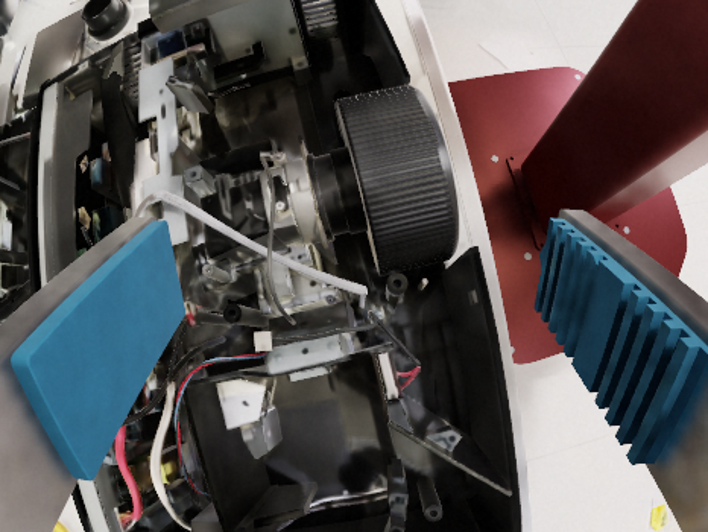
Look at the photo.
**Question:** Report the depth value at the white flat ribbon cable at <259, 248>.
**Answer:** About 0.19 meters.

**Question:** Could you tell me how far apart the white flat ribbon cable at <259, 248> and the spot at <275, 450> really are?
**Answer:** 0.13 meters

**Question:** distance from camera to the spot at <113, 517>?
**Answer:** Estimated at 0.17 meters.

